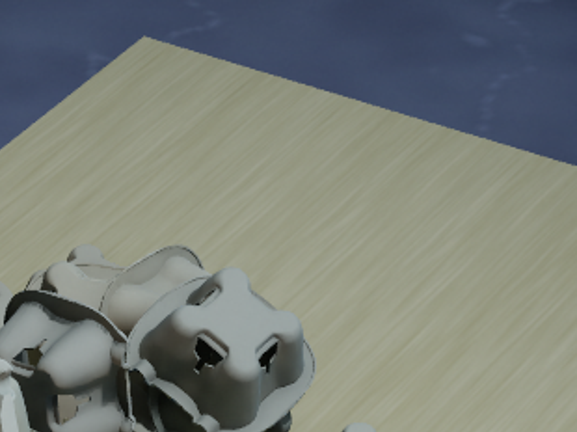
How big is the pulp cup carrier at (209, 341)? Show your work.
Real size ≈ 11.0 cm
Edges: (159, 298), (290, 410)
Apparent size = √((290 − 159)² + (410 − 298)²) = 172 px
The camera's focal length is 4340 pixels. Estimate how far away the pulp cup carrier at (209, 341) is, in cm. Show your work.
Distance from the camera = focal length × real size ÷ apparent size = 4340 × 11.0 ÷ 172 = 277.6 cm
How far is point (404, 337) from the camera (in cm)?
289.4
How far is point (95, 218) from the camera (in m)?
3.019
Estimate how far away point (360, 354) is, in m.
2.875
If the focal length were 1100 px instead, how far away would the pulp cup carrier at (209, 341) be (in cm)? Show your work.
Distance from the camera = focal length × real size ÷ apparent size = 1100 × 11.0 ÷ 172 = 70.3 cm
